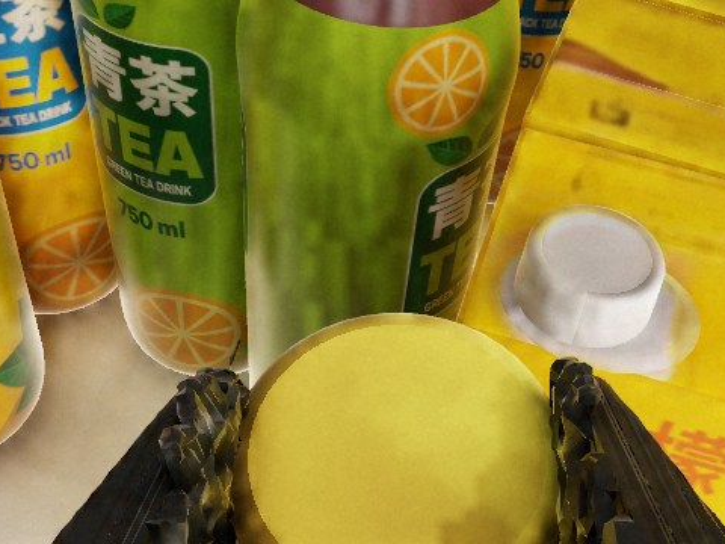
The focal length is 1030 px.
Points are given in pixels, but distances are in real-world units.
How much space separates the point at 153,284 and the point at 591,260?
0.726ft

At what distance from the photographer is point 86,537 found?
2.62 inches

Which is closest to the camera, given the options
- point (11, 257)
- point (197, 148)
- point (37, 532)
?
point (197, 148)

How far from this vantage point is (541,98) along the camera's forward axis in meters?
0.23

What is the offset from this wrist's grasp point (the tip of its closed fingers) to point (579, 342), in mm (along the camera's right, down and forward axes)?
(36, -1, 87)

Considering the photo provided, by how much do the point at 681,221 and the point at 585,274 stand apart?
0.135ft

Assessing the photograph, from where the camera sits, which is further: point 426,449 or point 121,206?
point 121,206

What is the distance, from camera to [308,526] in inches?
3.37

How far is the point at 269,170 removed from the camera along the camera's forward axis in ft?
0.90

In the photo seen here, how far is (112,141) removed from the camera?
328 millimetres

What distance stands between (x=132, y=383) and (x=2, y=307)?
0.263 feet

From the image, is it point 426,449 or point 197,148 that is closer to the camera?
point 426,449

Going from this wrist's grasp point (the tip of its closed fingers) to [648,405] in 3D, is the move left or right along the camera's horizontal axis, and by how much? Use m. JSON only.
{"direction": "right", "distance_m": 0.049}

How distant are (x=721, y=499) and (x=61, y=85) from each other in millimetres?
251

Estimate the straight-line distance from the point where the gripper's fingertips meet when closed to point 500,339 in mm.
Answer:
94

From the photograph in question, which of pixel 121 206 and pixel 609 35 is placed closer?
pixel 609 35

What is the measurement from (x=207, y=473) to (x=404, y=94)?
17.3 cm

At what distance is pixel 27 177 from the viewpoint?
1.204 feet

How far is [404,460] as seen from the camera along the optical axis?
8.9 centimetres

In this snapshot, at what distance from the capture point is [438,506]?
8.6cm

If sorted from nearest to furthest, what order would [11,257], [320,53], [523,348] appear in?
[523,348]
[320,53]
[11,257]

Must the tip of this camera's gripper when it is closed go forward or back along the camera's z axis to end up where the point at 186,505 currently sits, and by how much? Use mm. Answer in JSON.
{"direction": "back", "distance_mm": 24}

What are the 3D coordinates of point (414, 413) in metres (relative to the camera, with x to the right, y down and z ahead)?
(0.005, 0.013, 0.092)

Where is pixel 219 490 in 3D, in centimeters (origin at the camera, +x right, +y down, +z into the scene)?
(-1.1, 1.7, 8.0)

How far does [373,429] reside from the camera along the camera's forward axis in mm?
91

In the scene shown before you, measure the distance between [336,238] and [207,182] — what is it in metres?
0.07

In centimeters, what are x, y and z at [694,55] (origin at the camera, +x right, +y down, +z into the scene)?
(8.2, -5.4, 25.0)
